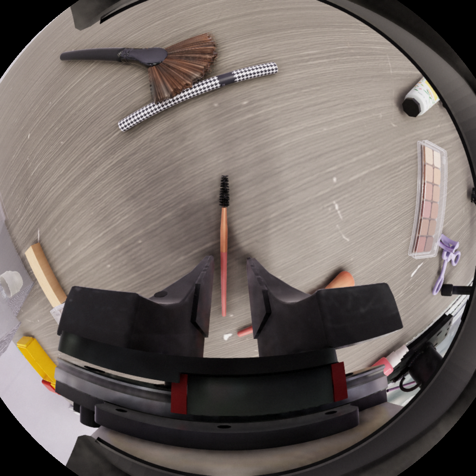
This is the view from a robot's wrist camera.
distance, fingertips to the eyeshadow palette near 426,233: 207 millimeters
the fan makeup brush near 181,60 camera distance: 100 millimeters
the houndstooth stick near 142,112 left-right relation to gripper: left
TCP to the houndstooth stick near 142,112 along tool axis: 61 millimeters
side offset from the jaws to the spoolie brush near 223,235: left 4 millimeters
